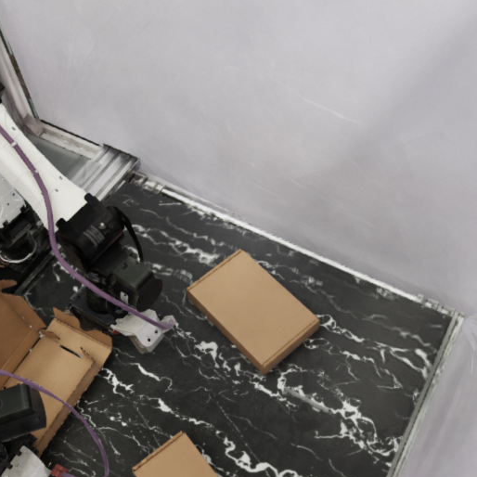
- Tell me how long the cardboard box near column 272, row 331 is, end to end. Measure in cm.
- 21.1 cm
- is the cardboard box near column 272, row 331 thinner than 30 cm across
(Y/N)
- Y
